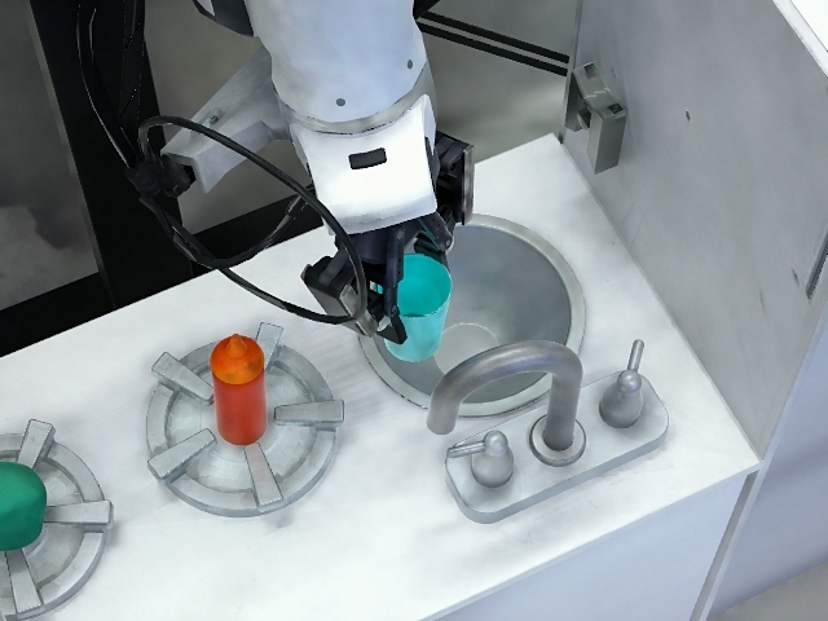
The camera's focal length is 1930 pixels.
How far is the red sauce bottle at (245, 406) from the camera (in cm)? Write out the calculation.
Physical size ≈ 3.4 cm
Edges: (214, 409), (266, 405)
Apparent size = √((266 − 214)² + (409 − 405)²) = 52 px
Distance from the camera = focal length × physical size / apparent size = 1930 × 3.4 / 52 = 126.2 cm
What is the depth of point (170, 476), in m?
1.291
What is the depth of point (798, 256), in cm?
113.6
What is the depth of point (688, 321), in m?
1.351
